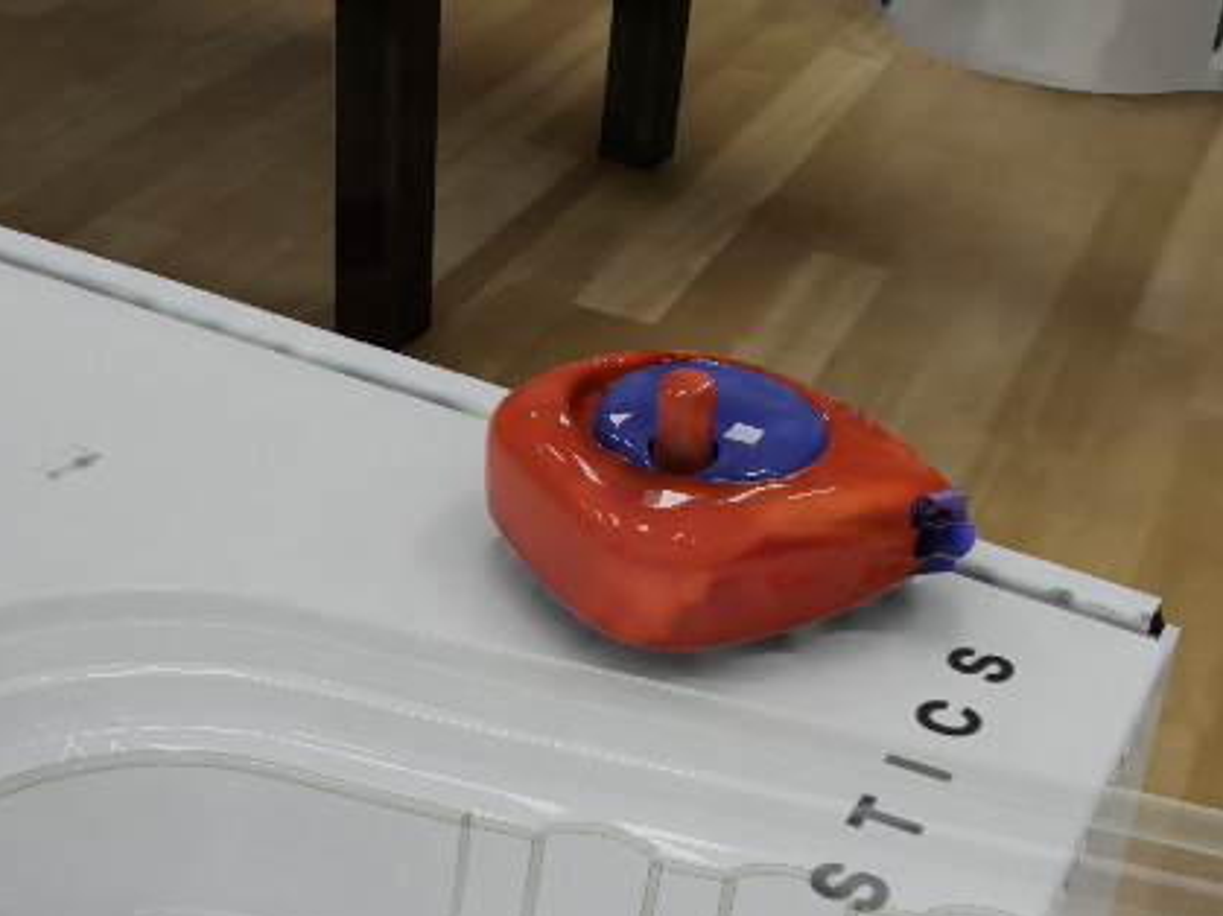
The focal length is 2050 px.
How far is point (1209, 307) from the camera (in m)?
0.689
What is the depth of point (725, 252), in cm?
66.8
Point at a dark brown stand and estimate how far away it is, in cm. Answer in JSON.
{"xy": [386, 30], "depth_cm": 53.0}
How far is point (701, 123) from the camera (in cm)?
75.2
